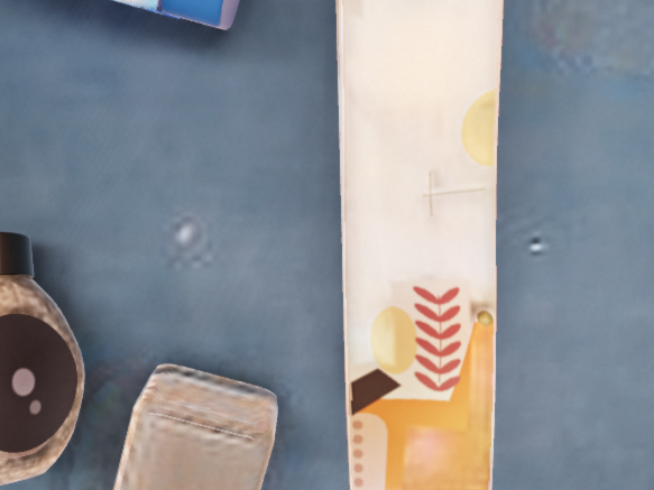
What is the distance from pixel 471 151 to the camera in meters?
0.308

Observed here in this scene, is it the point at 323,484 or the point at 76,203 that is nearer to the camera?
the point at 76,203

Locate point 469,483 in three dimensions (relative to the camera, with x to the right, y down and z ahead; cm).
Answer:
(5.1, 8.6, 32.9)

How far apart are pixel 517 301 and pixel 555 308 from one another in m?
0.017

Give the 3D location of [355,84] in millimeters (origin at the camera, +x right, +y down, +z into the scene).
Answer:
(9, -52, 302)

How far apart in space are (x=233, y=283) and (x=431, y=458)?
12.3cm

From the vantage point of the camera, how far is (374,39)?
11.80 inches

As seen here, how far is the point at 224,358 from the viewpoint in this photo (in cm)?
40.8

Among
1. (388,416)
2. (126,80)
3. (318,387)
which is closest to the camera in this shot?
(388,416)

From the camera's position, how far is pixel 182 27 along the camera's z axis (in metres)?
0.380

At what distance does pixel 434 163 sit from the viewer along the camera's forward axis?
0.308 meters

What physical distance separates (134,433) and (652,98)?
25.1 centimetres

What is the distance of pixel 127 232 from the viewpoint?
1.302 feet

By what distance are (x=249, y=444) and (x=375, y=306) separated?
0.084 m

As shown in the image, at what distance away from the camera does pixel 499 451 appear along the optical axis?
0.417 meters

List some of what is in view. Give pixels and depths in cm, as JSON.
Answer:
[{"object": "bottle", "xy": [168, 484], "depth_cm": 36.1}]

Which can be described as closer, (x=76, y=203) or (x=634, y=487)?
(x=76, y=203)

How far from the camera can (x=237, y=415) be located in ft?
1.231
